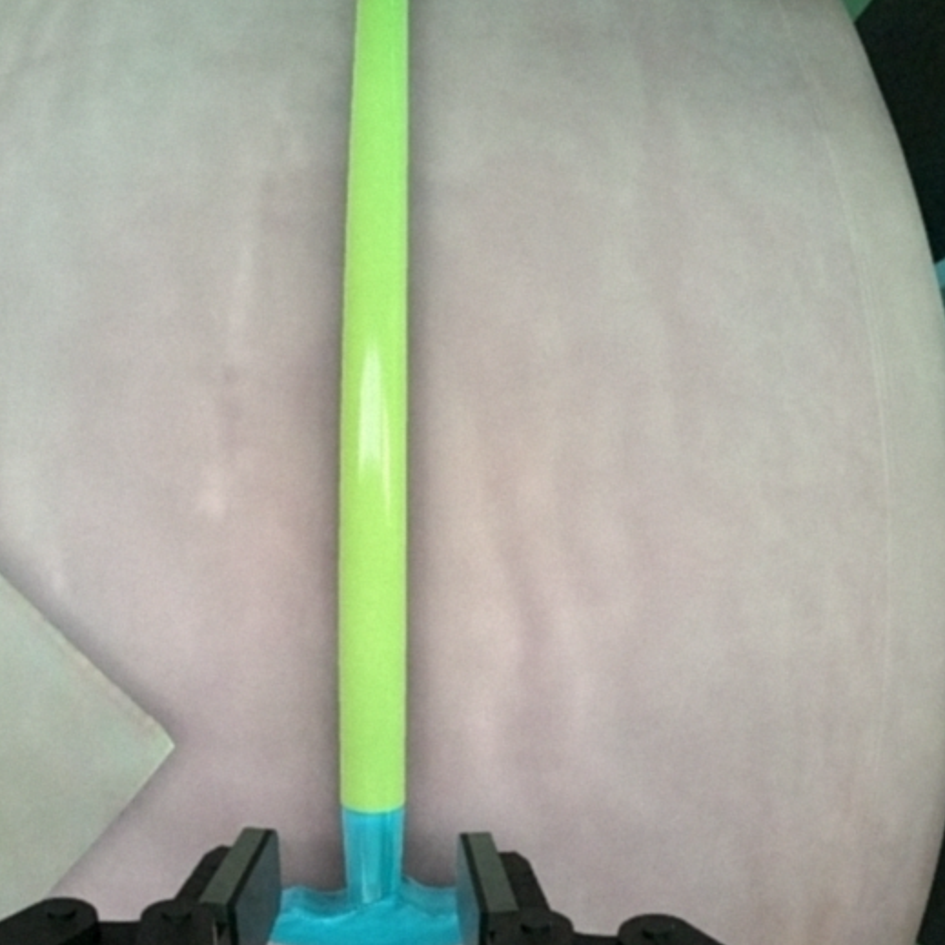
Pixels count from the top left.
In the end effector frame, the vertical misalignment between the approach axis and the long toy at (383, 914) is 0.04 m down.
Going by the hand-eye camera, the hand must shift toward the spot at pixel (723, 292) up.
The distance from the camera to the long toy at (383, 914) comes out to 0.16 m.
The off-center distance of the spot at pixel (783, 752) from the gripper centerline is 0.14 m right.
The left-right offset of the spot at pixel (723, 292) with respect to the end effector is 0.12 m right.
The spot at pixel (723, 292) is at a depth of 0.20 m.
